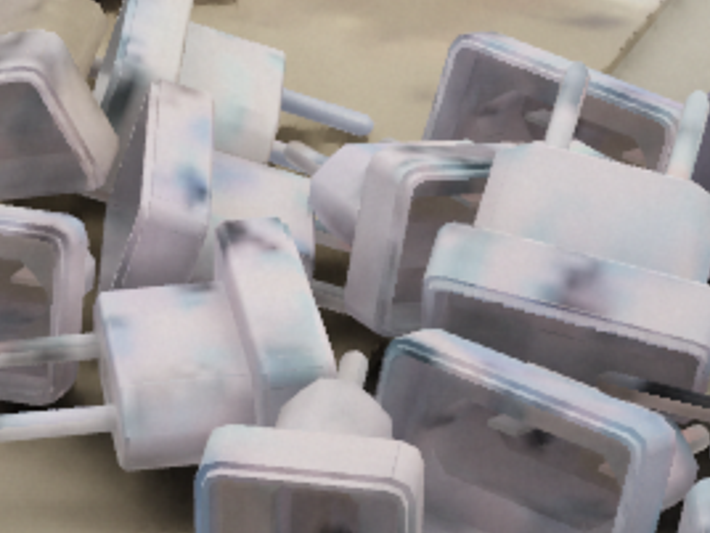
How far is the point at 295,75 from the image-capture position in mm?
537

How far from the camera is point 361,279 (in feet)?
1.474

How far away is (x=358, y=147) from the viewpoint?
1.533 ft

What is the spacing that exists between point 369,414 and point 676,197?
0.236 ft

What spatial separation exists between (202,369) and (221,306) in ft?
0.055

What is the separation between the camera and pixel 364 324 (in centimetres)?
46.6

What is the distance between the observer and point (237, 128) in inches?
19.30

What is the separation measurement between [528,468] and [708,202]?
4.8cm

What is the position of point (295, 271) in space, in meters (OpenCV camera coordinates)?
(-0.009, 0.001, 0.426)

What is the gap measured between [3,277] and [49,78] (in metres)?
0.033

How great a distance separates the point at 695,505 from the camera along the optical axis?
38.7 cm

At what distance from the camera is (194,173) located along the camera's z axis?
45.1 cm

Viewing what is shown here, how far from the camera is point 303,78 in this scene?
0.536 metres

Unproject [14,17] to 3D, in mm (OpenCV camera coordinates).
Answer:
(-56, -41, 480)

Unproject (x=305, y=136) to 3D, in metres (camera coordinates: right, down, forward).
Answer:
(-0.009, -0.023, 0.518)

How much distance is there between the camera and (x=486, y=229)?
42.5 cm
